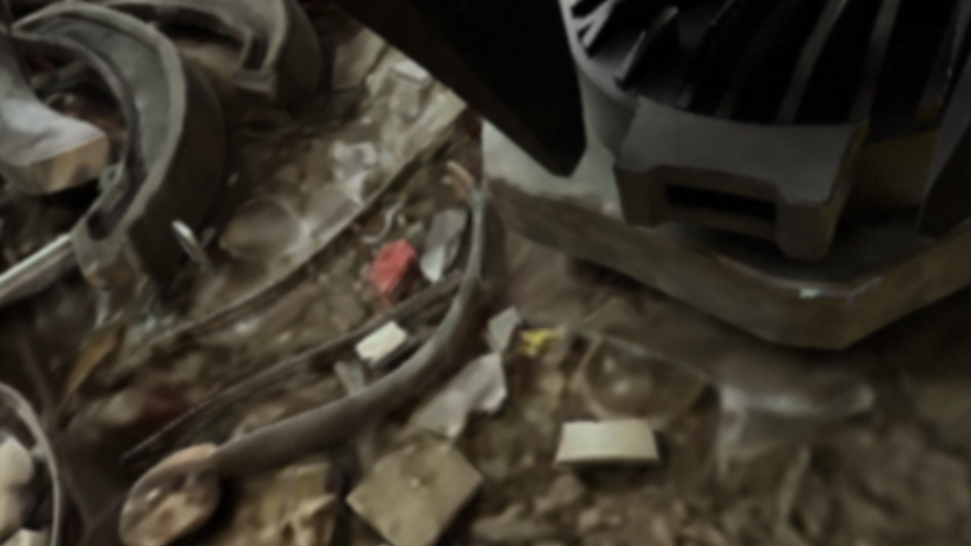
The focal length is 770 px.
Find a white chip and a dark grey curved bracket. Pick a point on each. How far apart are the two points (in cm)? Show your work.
White chip: pixel (633, 440), depth ≈ 19.1 cm
Dark grey curved bracket: pixel (154, 81), depth ≈ 29.1 cm
Difference in the image plane ≈ 20.0 cm
Depth difference = 29.1 − 19.1 = 10.0 cm
Straight-line distance = √(difference in the image plane² + depth difference²) = √(20.0² + 10.0²) = 22.4 cm
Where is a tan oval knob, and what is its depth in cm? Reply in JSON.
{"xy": [165, 491], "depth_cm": 21.4}
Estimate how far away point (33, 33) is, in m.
0.32
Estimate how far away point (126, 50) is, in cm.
30.4
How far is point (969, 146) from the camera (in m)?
0.10
